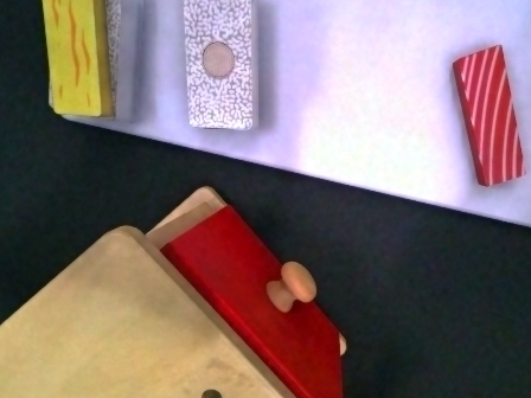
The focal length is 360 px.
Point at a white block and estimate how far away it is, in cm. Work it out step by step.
Pixel: (228, 50)
Edges: (186, 58), (258, 58)
Apparent span = 258 − 186 = 72 px
Real span ≈ 3.8 cm
Distance from the camera = focal length × real span ÷ apparent span = 360 × 3.8 ÷ 72 = 19.0 cm
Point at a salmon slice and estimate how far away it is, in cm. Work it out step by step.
Pixel: (497, 129)
Edges: (476, 52), (502, 182)
Apparent span = √((502 − 476)² + (182 − 52)²) = 133 px
Real span ≈ 7.5 cm
Distance from the camera = focal length × real span ÷ apparent span = 360 × 7.5 ÷ 133 = 20.3 cm
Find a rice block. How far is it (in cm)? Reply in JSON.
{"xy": [127, 4], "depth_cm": 19.2}
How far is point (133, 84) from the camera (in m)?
0.211
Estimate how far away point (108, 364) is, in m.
0.143
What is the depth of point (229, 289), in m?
0.158
